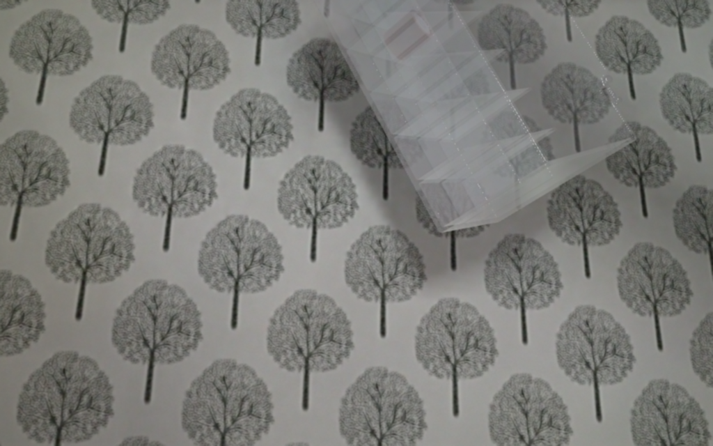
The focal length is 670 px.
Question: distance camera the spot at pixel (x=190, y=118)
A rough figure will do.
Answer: I'd estimate 17 in.

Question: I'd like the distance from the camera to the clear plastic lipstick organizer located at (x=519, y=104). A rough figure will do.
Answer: Maybe 16 in.

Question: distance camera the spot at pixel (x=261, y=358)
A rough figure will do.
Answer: 15 in from the camera.

